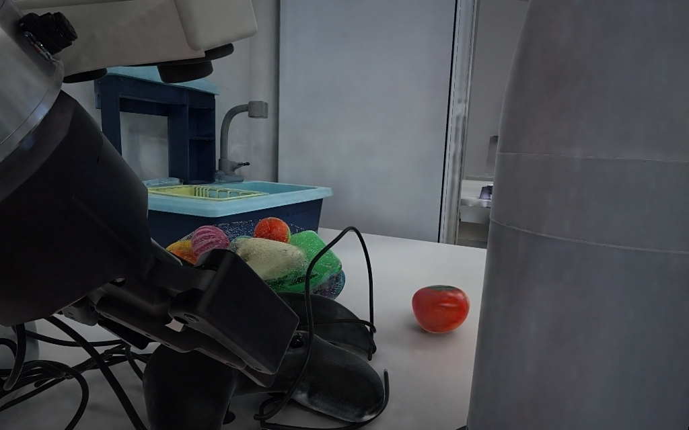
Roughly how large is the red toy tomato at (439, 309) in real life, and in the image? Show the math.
Real span ≈ 5.9 cm
Edge pixels: (412, 309), (469, 309)
Apparent span = 469 − 412 = 57 px
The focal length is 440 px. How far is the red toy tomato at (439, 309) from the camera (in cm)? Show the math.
Distance = focal length × real span ÷ apparent span = 440 × 5.9 ÷ 57 = 45.5 cm
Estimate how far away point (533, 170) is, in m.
0.158
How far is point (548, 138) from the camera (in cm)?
15.2
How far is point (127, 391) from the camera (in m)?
0.331
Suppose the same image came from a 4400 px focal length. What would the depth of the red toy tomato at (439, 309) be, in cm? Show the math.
Distance = focal length × real span ÷ apparent span = 4400 × 5.9 ÷ 57 = 455.4 cm
